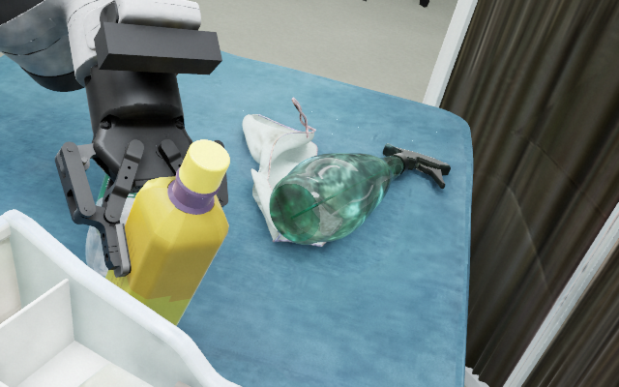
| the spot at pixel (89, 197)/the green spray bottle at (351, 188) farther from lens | The green spray bottle at (351, 188) |
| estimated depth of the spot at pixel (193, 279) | 51.3 centimeters |
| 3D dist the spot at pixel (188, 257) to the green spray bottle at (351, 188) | 26.2 centimeters |
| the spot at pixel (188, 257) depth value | 48.4 centimeters |
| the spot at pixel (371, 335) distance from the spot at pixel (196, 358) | 36.7 centimeters |
